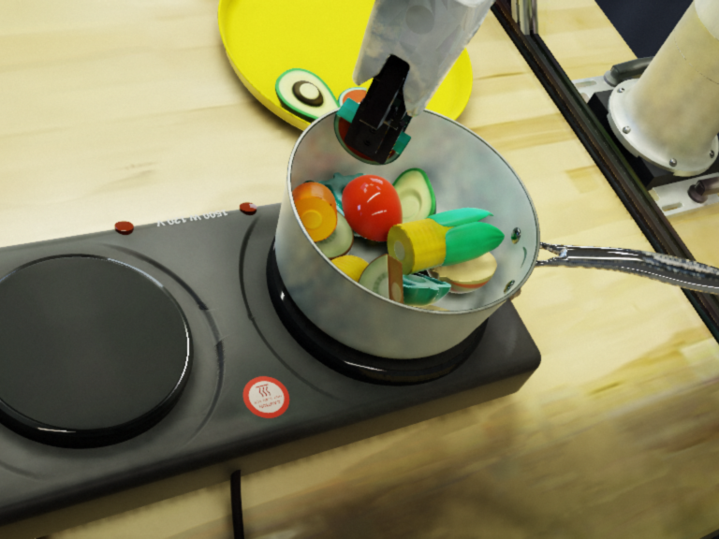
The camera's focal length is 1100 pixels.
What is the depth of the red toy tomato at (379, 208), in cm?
80.2
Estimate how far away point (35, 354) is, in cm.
68.0
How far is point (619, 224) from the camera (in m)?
1.063
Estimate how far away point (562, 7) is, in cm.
123.8
